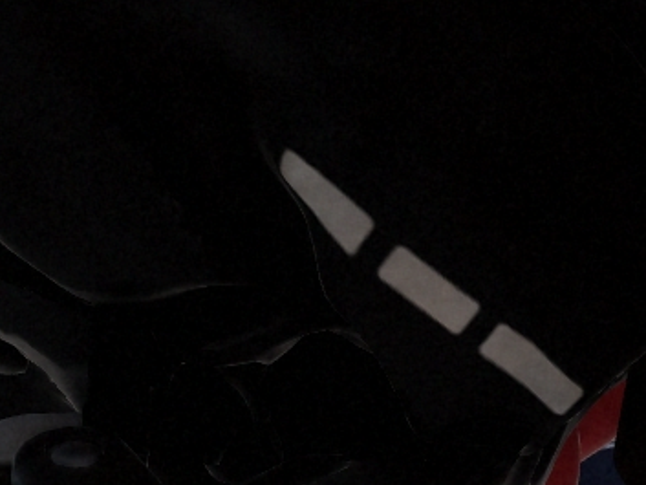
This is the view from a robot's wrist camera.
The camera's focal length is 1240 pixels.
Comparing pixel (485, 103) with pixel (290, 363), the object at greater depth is pixel (290, 363).
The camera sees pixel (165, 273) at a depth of 15.3 centimeters.
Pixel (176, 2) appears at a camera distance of 14.3 centimeters.
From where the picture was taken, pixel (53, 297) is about 16.2 centimeters away.
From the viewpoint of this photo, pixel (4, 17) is 14.3 centimeters away.
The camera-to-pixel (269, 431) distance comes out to 16.3 centimeters.
